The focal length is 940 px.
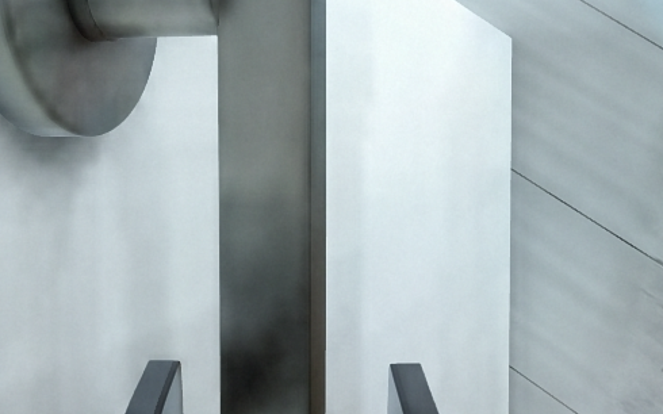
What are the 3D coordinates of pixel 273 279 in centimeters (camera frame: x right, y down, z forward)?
(-1.2, 1.5, 20.0)

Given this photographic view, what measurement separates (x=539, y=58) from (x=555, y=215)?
0.185 metres

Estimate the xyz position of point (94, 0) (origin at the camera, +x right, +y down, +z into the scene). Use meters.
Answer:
(-0.051, -0.044, 0.199)

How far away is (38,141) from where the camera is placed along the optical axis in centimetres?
21.3

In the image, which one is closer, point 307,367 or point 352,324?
point 307,367

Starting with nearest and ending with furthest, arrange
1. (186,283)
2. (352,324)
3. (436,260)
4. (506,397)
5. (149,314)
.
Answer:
(149,314)
(186,283)
(352,324)
(436,260)
(506,397)

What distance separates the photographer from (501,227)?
102.6cm

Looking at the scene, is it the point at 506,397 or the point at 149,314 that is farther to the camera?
the point at 506,397

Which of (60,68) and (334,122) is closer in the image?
(60,68)

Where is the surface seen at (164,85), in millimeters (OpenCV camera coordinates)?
(-49, -35, 272)

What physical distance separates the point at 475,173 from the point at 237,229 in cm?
66.1

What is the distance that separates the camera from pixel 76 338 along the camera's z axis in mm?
232

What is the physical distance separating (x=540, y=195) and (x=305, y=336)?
37.67 inches

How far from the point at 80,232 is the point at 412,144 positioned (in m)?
0.382

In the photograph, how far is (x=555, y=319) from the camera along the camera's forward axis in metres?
1.129

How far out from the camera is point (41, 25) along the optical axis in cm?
19.2

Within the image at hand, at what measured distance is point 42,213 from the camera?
8.50 inches

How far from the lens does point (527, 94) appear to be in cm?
111.6

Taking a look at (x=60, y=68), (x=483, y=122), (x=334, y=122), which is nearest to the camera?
(x=60, y=68)

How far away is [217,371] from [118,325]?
2.77 inches

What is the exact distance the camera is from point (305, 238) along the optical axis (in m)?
0.197

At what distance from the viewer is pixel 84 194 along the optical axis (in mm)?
233

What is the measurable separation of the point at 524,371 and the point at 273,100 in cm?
100.4
